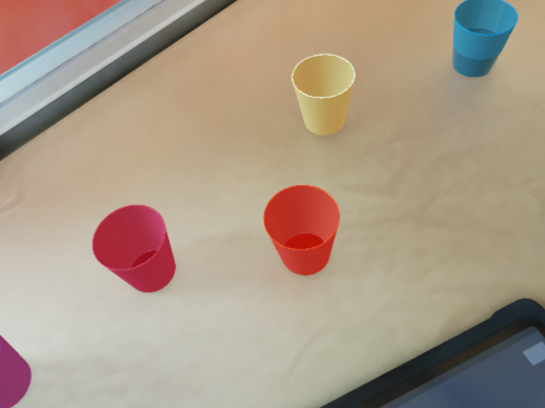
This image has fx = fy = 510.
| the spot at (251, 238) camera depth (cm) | 61.8 |
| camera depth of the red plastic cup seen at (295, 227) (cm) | 60.3 |
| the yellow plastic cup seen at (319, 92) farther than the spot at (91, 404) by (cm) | 17.2 |
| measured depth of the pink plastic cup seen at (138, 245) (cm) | 60.9 |
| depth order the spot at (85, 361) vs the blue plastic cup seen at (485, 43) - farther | blue plastic cup seen at (485, 43) |
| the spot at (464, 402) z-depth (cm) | 48.1 |
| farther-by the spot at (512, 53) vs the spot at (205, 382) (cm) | 20.9 |
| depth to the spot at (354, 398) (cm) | 49.3 |
